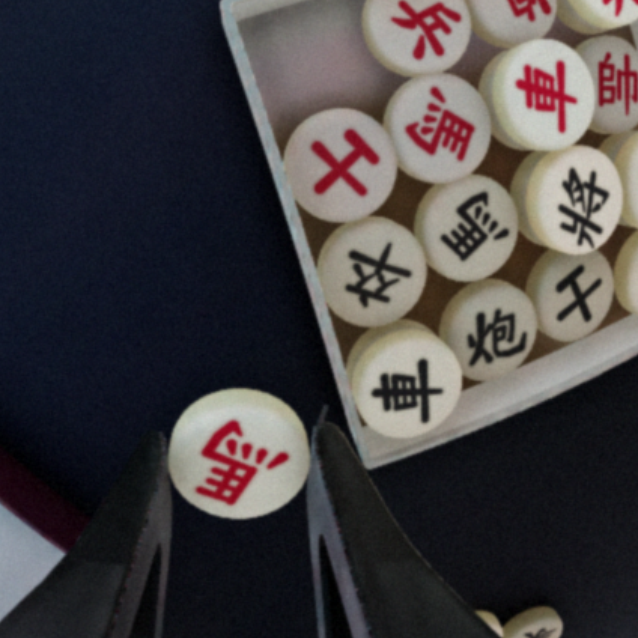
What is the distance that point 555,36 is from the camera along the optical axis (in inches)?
5.29

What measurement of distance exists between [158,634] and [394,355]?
78 mm

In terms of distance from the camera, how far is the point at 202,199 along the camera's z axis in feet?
0.454

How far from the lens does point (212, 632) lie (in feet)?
0.602

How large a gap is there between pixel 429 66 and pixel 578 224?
53 millimetres

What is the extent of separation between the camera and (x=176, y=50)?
12.6 cm

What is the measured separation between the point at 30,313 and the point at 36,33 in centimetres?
7.5

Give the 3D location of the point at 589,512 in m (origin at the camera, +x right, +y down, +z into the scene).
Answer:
(0.100, 0.074, 0.190)

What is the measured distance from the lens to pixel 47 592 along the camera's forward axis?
0.190ft

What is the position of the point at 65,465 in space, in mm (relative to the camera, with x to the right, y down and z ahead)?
(-73, 46, 156)

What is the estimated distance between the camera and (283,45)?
12.6 cm

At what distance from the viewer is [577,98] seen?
12.1cm

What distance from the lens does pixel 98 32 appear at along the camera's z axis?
0.122m

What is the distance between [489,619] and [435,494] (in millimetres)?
66

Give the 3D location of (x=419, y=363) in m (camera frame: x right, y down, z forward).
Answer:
(0.024, 0.011, 0.134)

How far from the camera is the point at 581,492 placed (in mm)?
187

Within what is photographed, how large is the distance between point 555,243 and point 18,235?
0.136m
